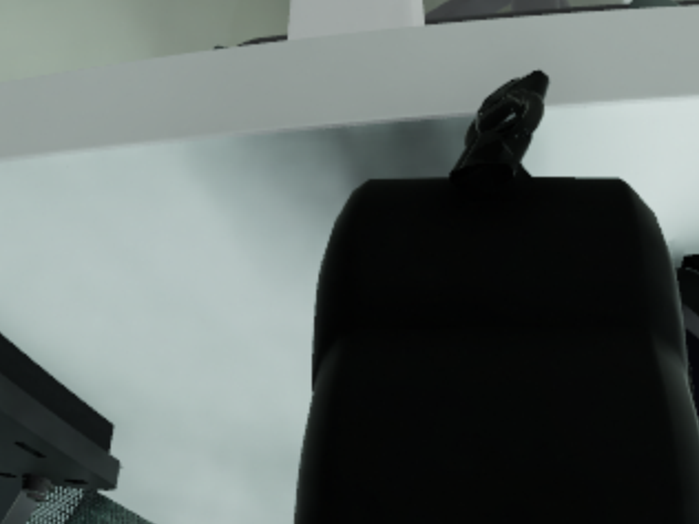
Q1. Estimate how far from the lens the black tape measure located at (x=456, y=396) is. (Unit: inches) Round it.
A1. 3 in

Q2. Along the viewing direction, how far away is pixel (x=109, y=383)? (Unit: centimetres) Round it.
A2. 27 cm

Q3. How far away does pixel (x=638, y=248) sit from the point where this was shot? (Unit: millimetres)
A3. 83 mm

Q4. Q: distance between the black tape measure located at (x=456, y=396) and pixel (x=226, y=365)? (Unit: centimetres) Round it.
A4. 18 cm

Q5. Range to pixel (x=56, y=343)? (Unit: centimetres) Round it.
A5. 25 cm

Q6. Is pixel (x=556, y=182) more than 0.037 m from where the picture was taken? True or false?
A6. true

